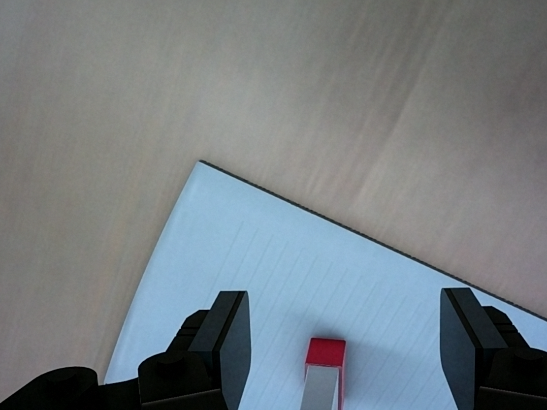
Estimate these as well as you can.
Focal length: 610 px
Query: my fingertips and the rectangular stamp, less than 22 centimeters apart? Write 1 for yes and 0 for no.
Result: 1
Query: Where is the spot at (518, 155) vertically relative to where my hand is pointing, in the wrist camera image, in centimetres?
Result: To line the gripper up with the spot at (518, 155) in its own frame, it must move 2.7 centimeters up.
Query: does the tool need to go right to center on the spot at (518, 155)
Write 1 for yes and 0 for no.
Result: 1
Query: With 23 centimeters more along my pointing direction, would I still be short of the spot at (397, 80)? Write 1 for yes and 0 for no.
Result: 0
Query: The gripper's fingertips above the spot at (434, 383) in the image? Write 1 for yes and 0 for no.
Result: 1.
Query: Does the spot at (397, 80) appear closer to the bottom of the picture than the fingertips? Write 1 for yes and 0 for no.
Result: 0.
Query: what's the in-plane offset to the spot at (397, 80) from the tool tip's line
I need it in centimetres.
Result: Centering the claw on the spot at (397, 80) means moving it 2.5 centimeters to the right and 6.0 centimeters up.
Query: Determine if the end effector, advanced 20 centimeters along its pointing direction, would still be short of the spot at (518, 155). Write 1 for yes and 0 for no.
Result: 0
